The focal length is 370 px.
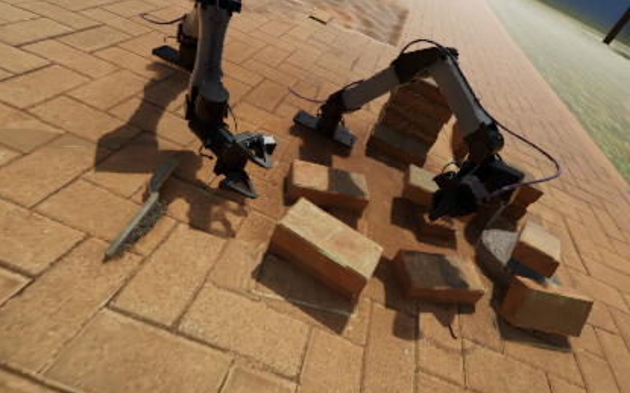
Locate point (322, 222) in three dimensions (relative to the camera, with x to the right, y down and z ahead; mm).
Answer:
(16, 50, 741)

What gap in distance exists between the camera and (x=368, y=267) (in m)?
0.695

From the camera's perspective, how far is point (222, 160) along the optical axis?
2.571 feet

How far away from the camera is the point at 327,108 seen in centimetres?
104.3

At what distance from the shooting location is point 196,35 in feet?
3.324

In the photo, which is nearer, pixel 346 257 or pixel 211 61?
pixel 346 257

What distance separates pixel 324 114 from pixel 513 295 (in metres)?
0.678

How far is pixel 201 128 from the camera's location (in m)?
0.801

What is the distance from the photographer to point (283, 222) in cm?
71.0

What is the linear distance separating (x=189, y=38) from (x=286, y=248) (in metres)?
0.676

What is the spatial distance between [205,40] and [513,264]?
35.78 inches

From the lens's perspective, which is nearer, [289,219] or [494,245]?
[289,219]

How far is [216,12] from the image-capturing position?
761 millimetres

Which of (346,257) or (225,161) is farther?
(225,161)

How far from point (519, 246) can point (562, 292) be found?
0.133m

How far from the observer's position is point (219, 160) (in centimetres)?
79.2

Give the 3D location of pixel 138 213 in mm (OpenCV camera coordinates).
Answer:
(-314, 27, 720)

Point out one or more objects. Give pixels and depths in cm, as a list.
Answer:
- brick (560, 305): 81.1 cm
- grey wire brush (151, 210): 73.7 cm
